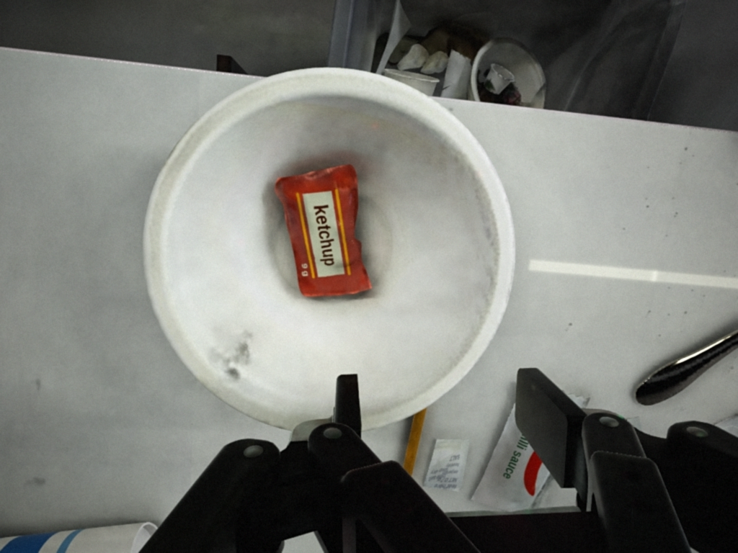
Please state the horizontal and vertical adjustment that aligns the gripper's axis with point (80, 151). left 6.5 in, up 3.5 in
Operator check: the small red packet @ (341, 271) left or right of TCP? left
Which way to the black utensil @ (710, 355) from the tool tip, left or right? right
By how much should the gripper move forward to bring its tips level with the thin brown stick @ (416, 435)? around 4.1 in
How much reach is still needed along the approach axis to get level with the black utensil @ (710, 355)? around 4.0 in
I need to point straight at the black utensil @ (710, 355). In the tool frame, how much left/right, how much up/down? right 7.3 in, down 1.1 in
